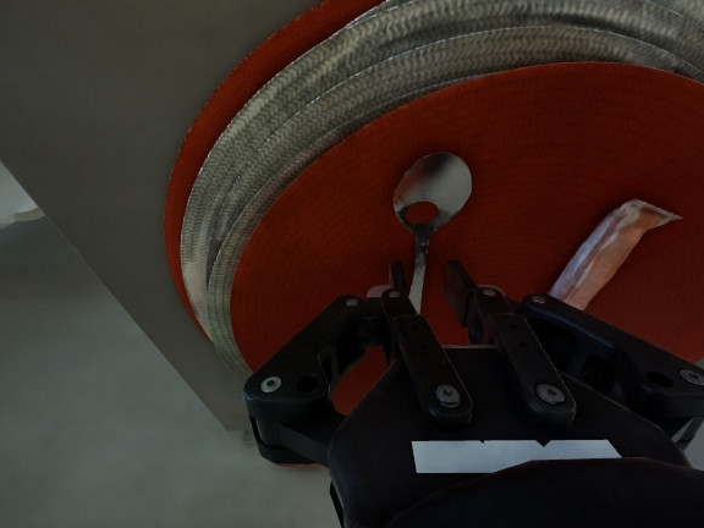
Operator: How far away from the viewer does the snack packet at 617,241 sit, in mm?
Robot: 154 millimeters.
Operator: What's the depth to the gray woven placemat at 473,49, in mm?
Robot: 113 millimeters.
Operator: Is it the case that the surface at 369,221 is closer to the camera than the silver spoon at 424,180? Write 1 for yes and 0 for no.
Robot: 0
